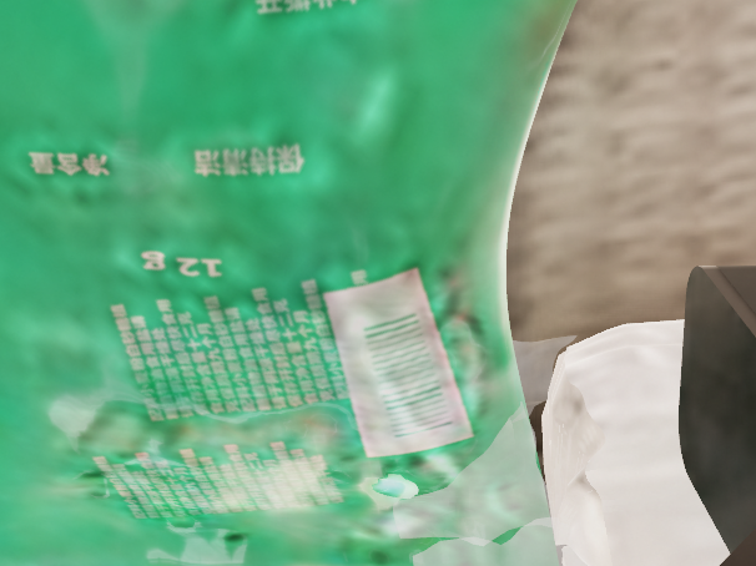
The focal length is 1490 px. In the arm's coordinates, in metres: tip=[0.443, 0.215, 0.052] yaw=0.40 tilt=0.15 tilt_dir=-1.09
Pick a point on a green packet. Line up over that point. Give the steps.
Green packet: at (139, 239)
Spot straight below the gripper: (254, 273)
Offset right in the picture ≈ -0.013 m
Offset up in the picture ≈ 0.002 m
Picture right, in the arm's axes = (cos(yaw), sin(yaw)) = (cos(0.40), sin(0.40)) = (0.921, 0.389)
Picture up, in the arm's axes = (-sin(yaw), cos(yaw)) = (-0.389, 0.921)
Move = offset right × picture right + offset up × picture up = -0.013 × (0.921, 0.389) + 0.002 × (-0.389, 0.921) = (-0.013, -0.003) m
New position = tip + move = (0.443, 0.215) + (-0.013, -0.003) = (0.430, 0.212) m
Length of the move = √((-0.013)² + (-0.003)²) = 0.013 m
Lined up before moving (within 0.02 m)? 0.013 < 0.02, so yes
